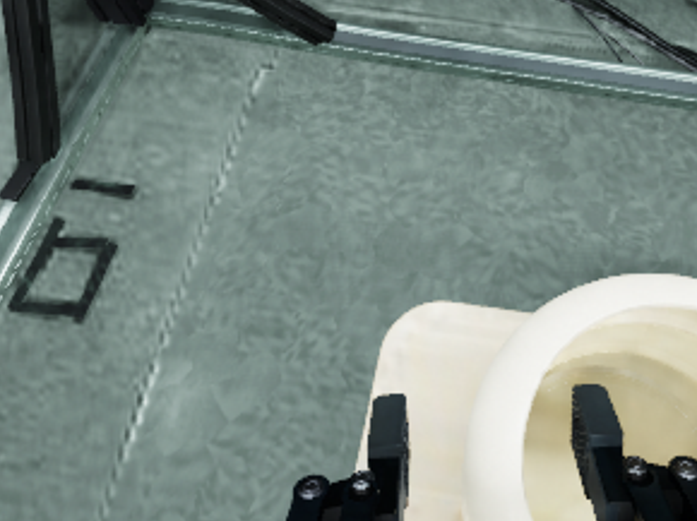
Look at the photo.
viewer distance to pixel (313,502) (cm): 13.6
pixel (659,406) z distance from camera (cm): 23.7
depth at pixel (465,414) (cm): 25.2
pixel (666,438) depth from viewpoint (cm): 23.3
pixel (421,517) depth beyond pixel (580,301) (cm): 7.8
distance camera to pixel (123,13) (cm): 111.7
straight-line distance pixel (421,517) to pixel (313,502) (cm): 12.0
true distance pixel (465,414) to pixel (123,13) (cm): 106.6
